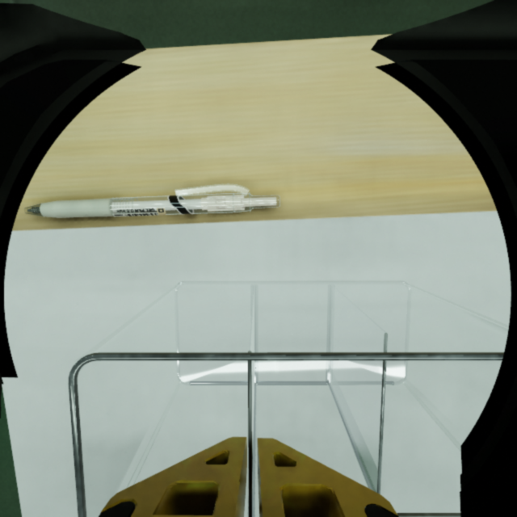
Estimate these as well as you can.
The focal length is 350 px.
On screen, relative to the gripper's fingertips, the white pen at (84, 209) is higher.
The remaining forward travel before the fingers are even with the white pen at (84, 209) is 12.0 centimetres.
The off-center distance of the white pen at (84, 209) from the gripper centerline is 9.6 centimetres to the left.
